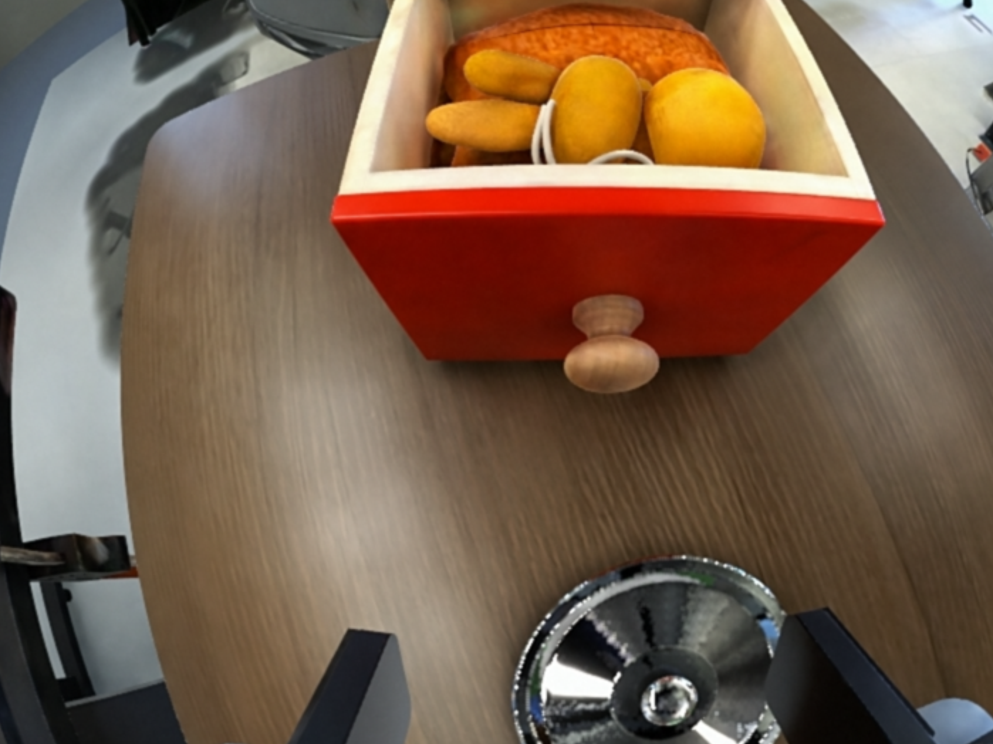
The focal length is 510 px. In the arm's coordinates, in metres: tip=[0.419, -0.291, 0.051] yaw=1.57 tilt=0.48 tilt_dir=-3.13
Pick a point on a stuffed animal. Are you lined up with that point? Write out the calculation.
Stuffed animal: pixel (631, 117)
Spot straight below the gripper: (572, 596)
Gap right in the image: about 0.013 m
Gap up in the image: about 0.111 m
Image right, in the arm's axes = (cos(yaw), sin(yaw)) = (cos(1.57), sin(1.57)) = (0.001, 1.000)
Image up, in the arm's axes = (-sin(yaw), cos(yaw)) = (-1.000, 0.001)
Move = gap right * image right + gap up * image up = 0.013 * (0.001, 1.000) + 0.111 * (-1.000, 0.001) = (-0.111, 0.013) m
Target = tip + move = (0.419, -0.291) + (-0.111, 0.013) = (0.308, -0.278) m
Length of the move = sqrt((-0.111)^2 + 0.013^2) = 0.112 m
Lined up (within 0.02 m)? 0.112 >= 0.02, so no
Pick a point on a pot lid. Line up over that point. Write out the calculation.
Pot lid: pixel (661, 709)
Spot straight below the gripper: (572, 596)
Gap right in the image: about 0.027 m
Gap up in the image: about -0.039 m
Image right, in the arm's axes = (cos(yaw), sin(yaw)) = (cos(1.57), sin(1.57)) = (0.001, 1.000)
Image up, in the arm's axes = (-sin(yaw), cos(yaw)) = (-1.000, 0.001)
Move = gap right * image right + gap up * image up = 0.027 * (0.001, 1.000) + (-0.039) * (-1.000, 0.001) = (0.039, 0.027) m
Target = tip + move = (0.419, -0.291) + (0.039, 0.027) = (0.458, -0.264) m
Length of the move = sqrt(0.039^2 + 0.027^2) = 0.047 m
Lined up already (within 0.02 m)? 0.047 >= 0.02, so no
